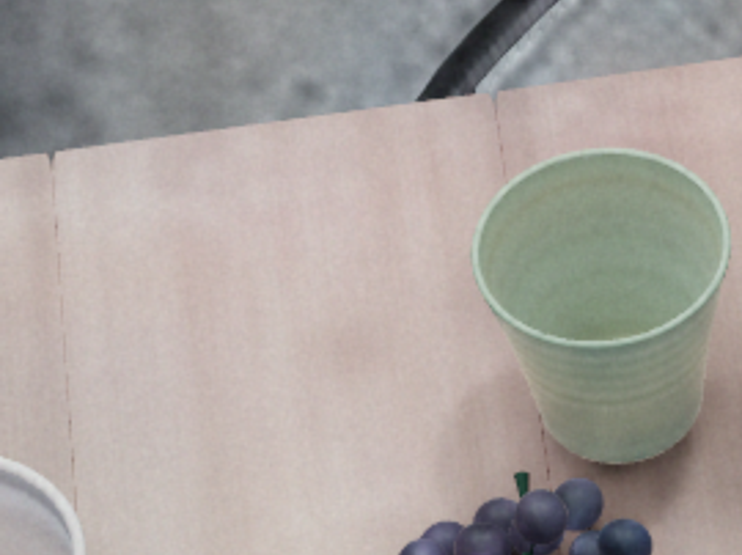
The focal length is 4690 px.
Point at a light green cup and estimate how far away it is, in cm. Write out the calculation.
Location: (572, 245)
Endpoints: (556, 156), (689, 429)
Size in pixels = sqrt((689 - 556)^2 + (429 - 156)^2) = 304 px
Actual size ≈ 9.5 cm
Depth = focal length * actual size / size in pixels = 4690 * 9.5 / 304 = 146.6 cm
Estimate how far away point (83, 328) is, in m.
1.519
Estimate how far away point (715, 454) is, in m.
1.480
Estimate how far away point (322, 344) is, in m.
1.512
